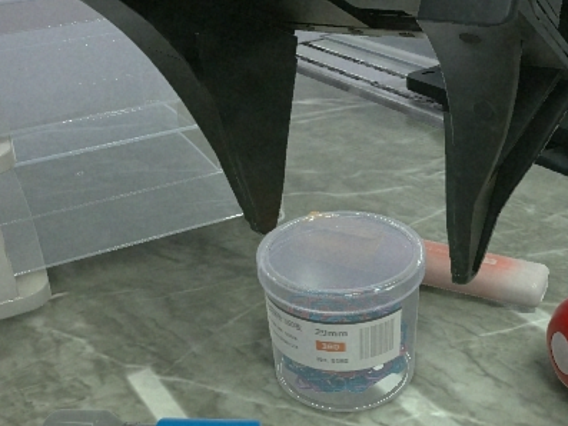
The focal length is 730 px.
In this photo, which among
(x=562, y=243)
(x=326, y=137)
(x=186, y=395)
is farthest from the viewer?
(x=326, y=137)

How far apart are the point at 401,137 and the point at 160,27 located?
285mm

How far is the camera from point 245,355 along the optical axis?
29.0cm

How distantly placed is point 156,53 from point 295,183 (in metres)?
0.201

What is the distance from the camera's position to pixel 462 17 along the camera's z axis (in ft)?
0.523

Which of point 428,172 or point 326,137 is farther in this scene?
point 326,137

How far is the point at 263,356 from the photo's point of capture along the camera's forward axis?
28.9 centimetres

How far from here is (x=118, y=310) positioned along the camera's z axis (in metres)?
0.325

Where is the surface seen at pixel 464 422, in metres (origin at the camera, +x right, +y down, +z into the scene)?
(0.062, 0.072, 0.248)

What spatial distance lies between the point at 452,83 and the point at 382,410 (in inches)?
4.88

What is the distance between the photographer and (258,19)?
0.887ft

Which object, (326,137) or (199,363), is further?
(326,137)

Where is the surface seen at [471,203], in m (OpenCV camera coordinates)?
(0.057, -0.003, 0.220)

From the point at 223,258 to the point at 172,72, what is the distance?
133mm

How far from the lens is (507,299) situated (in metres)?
0.303

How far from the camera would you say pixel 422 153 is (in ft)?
1.511

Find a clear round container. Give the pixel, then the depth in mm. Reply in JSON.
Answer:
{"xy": [341, 375], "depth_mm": 248}

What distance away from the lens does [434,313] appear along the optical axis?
30.6cm
